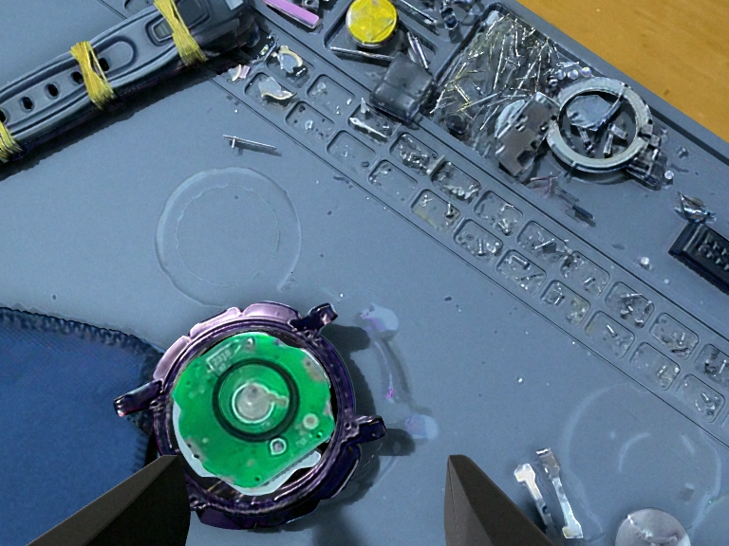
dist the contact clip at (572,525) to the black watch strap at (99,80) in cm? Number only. 17.3
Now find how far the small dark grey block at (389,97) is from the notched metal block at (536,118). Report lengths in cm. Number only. 4.1
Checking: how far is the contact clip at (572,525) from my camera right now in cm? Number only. 13.7
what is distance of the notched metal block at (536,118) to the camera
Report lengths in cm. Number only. 14.6
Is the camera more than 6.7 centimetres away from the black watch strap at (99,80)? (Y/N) Y.
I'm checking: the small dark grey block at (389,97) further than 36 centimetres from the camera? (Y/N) N.
